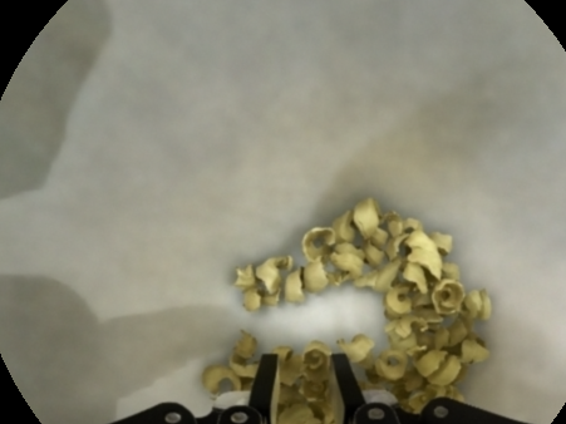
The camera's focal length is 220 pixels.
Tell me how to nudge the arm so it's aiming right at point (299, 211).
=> Left 2 mm and up 75 mm
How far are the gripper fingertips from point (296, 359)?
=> ~21 mm
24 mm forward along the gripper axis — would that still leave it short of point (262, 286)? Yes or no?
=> Yes
